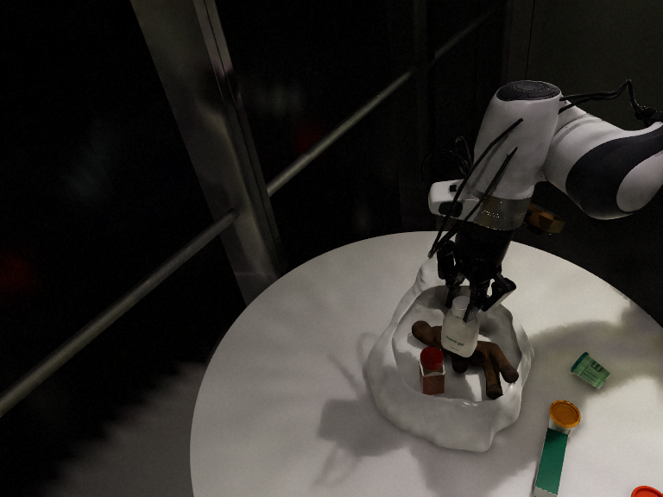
farther from camera: the bottle at (x=465, y=340) or the surface at (x=534, y=160)?
The bottle at (x=465, y=340).
What's the distance between the green lid play dough container at (x=594, y=371) and the surface at (x=436, y=418)?
31.8 centimetres.
which is deeper the surface at (x=406, y=353) or the green block at (x=547, y=488)
The surface at (x=406, y=353).
Camera distance of the surface at (x=201, y=242)?
114.2 centimetres.
How far into the scene is the green lid play dough container at (x=594, y=371), counting from the camera?
89.2 centimetres.
Which one is closer up, the surface at (x=453, y=311) or the red lid spice jar at (x=431, y=380)?
The surface at (x=453, y=311).
Is the surface at (x=436, y=418) less than 34 centimetres out from the lens?
No.
